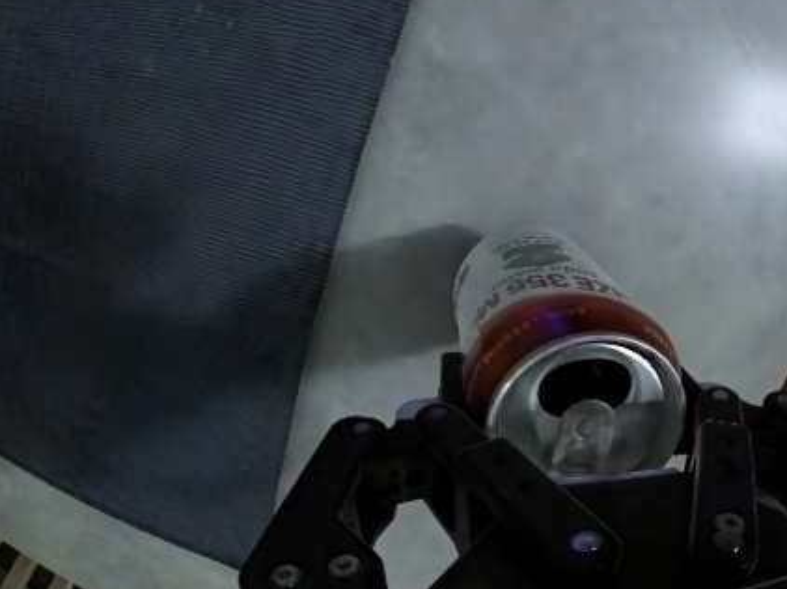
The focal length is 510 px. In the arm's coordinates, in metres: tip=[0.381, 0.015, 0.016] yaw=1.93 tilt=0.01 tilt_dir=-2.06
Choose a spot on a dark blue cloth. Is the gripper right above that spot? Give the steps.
Dark blue cloth: at (124, 92)
Spot straight below the gripper: (526, 309)
Offset right in the picture ≈ -0.223 m
Offset up in the picture ≈ 0.125 m
Picture right, in the arm's axes = (cos(yaw), sin(yaw)) = (cos(1.93), sin(1.93)) = (-0.352, 0.936)
Picture up, in the arm's axes = (-sin(yaw), cos(yaw)) = (-0.936, -0.352)
Move = offset right × picture right + offset up × picture up = -0.223 × (-0.352, 0.936) + 0.125 × (-0.936, -0.352) = (-0.039, -0.253) m
Target = tip + move = (0.381, 0.015) + (-0.039, -0.253) = (0.342, -0.238) m
Length of the move = √((-0.039)² + (-0.253)²) = 0.256 m
Lined up (within 0.02 m)? 0.256 ≥ 0.02, so no
